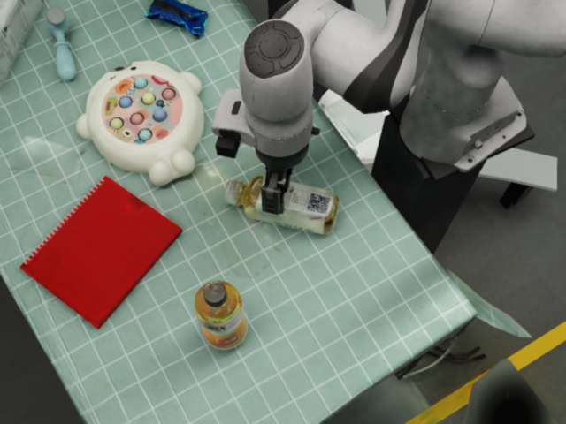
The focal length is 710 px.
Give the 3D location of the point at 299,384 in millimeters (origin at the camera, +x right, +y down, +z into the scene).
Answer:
(25, 264, 1092)

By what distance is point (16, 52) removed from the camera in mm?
1325

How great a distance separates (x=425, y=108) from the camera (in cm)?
114.8

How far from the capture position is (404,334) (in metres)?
1.12

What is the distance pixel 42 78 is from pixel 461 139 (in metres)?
0.76

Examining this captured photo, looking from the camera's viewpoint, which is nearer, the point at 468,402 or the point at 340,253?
the point at 340,253

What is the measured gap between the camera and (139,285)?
3.795ft

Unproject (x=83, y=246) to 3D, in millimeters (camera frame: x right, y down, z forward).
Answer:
(-327, 56, 1171)

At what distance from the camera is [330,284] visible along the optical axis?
1.16 metres

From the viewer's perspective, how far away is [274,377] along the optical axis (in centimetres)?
109.6

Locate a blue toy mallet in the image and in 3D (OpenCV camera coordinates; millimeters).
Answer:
(57,26), at (-410, -338, 1298)

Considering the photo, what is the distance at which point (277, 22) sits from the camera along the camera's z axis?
0.81m

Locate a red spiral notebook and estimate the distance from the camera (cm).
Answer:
(88, 282), 114.6 cm

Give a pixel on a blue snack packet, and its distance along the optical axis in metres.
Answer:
(187, 15), 1.346 metres

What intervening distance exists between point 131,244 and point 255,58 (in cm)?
49.0

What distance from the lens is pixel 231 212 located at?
47.51 inches

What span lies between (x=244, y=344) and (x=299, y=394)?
0.12 m

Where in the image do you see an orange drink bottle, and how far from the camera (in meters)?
(223, 335), 1.036 meters

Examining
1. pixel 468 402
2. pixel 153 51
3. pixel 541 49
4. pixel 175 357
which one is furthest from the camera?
pixel 468 402

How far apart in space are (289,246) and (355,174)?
175 mm

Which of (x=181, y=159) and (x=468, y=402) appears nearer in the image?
(x=181, y=159)
